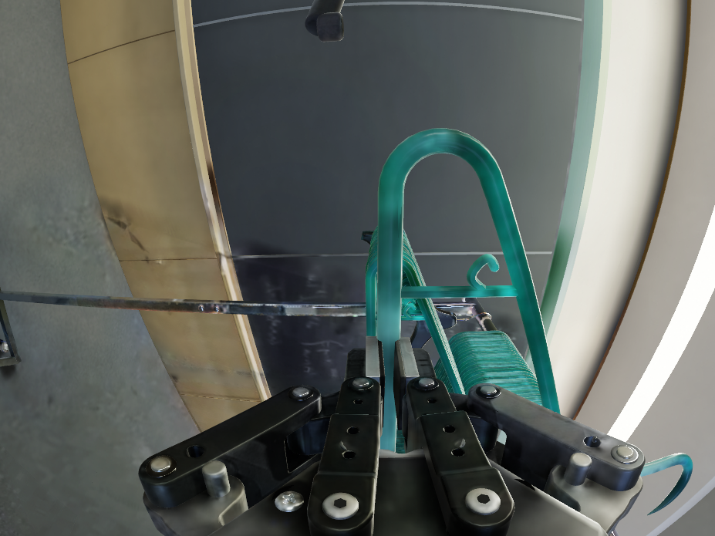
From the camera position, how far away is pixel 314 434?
0.11m

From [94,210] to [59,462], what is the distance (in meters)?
1.19

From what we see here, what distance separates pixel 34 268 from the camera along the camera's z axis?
1220mm

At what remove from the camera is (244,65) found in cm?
132.0

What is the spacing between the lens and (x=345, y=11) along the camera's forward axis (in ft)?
3.94

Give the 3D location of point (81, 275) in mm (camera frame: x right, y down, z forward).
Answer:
(-1289, 37, 1524)

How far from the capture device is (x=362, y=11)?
1197mm

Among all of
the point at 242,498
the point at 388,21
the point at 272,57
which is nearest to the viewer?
the point at 242,498

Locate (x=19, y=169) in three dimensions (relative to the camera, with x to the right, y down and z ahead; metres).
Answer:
(-1.325, -0.382, 1.106)

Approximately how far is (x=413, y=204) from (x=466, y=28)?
0.74 metres

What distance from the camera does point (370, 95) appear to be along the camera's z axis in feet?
4.49

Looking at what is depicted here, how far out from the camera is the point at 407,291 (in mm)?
149

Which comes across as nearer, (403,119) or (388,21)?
(388,21)

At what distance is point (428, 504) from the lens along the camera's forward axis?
0.07 meters

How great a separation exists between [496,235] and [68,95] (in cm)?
205.2

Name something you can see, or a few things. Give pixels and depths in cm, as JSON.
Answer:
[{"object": "clothes rack", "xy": [282, 309], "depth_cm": 82.7}, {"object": "green hanger", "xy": [493, 176], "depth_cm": 13.6}]

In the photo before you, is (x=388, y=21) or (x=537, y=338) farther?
(x=388, y=21)

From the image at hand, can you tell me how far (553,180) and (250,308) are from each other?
133.0 cm
